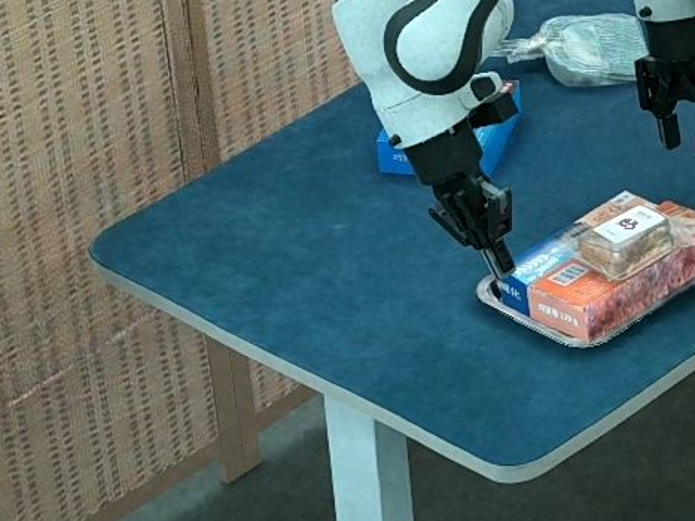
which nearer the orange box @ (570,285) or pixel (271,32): the orange box @ (570,285)
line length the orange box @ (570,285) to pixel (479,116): 0.21 metres
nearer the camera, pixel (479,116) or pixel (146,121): pixel (479,116)
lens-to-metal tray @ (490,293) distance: 3.78 metres
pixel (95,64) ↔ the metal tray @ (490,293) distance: 0.78 metres
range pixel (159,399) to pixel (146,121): 0.42 metres
